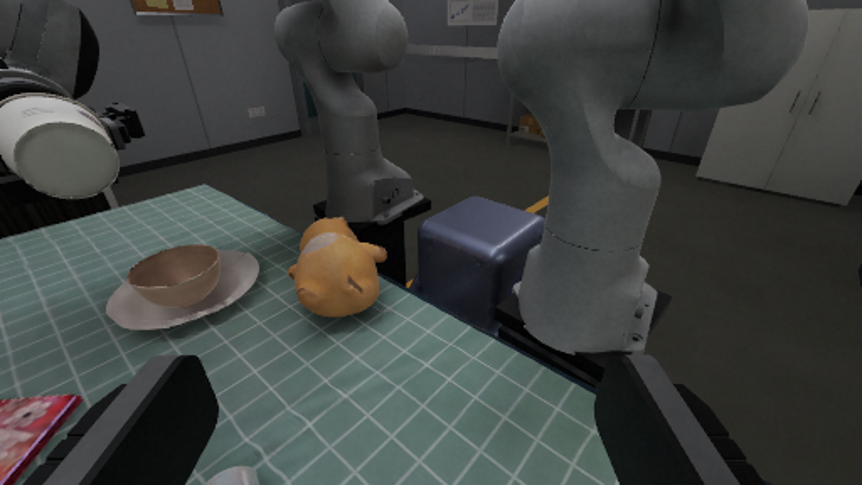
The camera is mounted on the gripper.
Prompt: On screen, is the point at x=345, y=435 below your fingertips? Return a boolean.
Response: true

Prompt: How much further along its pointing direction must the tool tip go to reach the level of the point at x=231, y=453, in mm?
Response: 158 mm

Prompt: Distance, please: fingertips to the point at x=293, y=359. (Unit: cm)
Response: 44.4 cm

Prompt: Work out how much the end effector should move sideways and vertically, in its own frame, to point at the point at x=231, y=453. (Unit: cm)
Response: 19.2 cm to the left, 30.0 cm down

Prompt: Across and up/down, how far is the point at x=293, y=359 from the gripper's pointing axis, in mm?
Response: 168 mm to the left, 301 mm down

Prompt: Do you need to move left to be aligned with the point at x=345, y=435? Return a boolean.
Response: true

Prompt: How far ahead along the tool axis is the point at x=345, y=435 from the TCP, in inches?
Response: 7.0 in

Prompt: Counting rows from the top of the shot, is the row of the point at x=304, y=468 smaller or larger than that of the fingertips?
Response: larger

